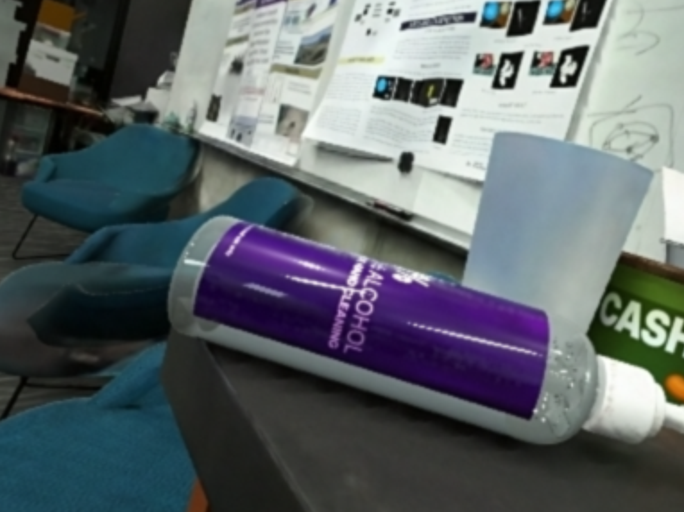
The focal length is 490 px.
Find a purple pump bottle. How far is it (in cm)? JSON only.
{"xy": [525, 396], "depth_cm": 16.1}
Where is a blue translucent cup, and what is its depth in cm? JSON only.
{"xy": [557, 188], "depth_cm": 24.1}
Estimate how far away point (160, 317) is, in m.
1.115
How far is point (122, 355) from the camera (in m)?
1.146
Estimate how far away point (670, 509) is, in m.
0.164
